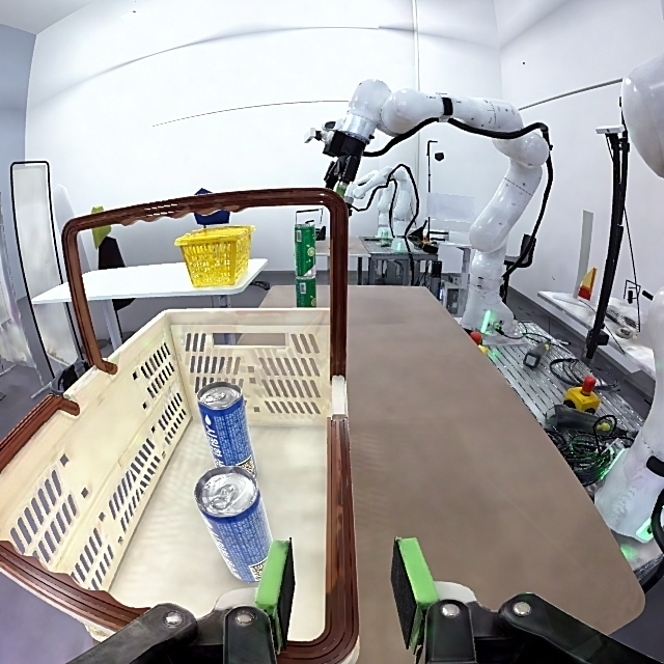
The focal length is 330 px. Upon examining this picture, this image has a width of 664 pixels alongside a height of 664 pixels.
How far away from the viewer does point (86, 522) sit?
20.7 cm

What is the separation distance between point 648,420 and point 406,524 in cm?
40.9

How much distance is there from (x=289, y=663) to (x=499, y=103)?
103.3 cm

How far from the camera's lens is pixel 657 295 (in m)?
0.310

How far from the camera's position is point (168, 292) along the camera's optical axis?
1131 mm

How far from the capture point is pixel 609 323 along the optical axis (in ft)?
3.101

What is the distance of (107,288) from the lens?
122.2 centimetres

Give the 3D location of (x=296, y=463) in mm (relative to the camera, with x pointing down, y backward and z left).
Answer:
(178, -416, 49)

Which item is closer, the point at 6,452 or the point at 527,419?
the point at 6,452

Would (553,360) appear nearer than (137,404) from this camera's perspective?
No

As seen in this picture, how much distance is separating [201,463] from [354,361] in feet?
1.269

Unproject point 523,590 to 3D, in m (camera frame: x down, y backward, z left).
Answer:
(0.272, -0.223, -0.201)

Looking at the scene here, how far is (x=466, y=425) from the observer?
0.488 metres

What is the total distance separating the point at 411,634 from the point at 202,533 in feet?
1.055

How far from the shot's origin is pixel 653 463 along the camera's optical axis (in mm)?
284

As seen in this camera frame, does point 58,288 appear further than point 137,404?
Yes

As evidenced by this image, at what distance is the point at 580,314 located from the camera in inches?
40.08
